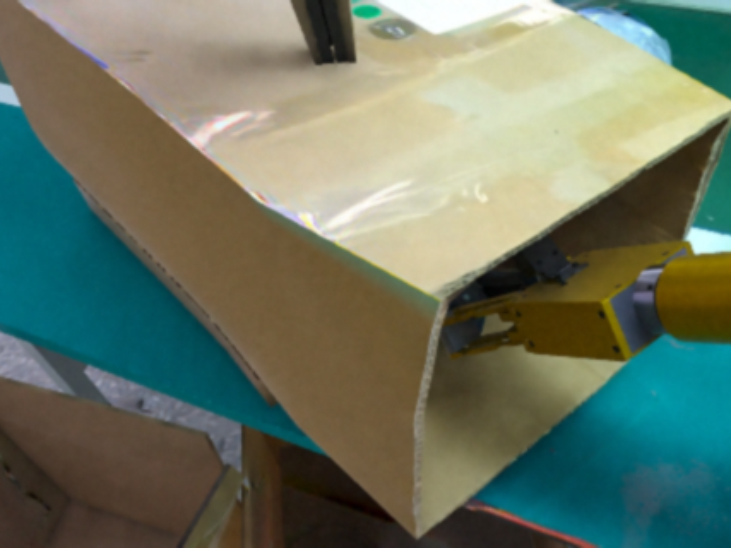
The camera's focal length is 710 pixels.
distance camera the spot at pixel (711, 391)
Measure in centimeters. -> Approximately 59.7 cm.
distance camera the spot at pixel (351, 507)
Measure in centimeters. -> Approximately 106.0 cm.
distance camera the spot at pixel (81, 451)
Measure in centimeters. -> Approximately 113.6 cm.
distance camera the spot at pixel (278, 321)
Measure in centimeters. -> Approximately 47.5 cm.
